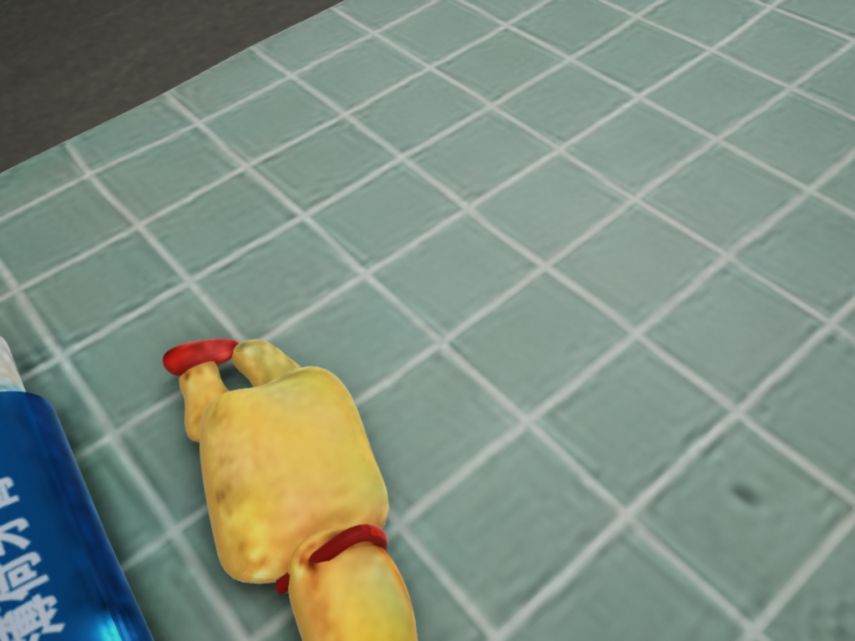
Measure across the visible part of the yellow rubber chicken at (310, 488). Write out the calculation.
Real span ≈ 4.4 cm
Opposite edges: (209, 518), (378, 469)
Apparent span = √((378 − 209)² + (518 − 469)²) = 176 px
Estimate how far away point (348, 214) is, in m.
0.267
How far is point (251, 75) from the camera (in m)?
0.325
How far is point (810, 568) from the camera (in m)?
0.179
